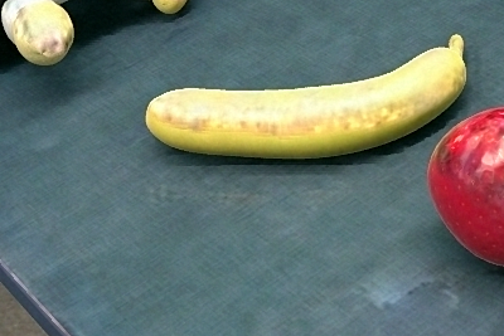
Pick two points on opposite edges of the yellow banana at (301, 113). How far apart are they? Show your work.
Real size ≈ 17.1 cm
Edges: (162, 141), (465, 81)
Apparent size = sqrt((465 - 162)^2 + (141 - 81)^2) = 309 px
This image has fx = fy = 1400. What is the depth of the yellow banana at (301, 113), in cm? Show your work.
Depth = focal length * real size / apparent size = 1400 * 17.1 / 309 = 77.5 cm
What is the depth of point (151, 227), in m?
0.75
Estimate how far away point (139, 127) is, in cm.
81.9
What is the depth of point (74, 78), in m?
0.87
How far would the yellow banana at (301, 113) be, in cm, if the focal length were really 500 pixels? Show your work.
Depth = focal length * real size / apparent size = 500 * 17.1 / 309 = 27.7 cm
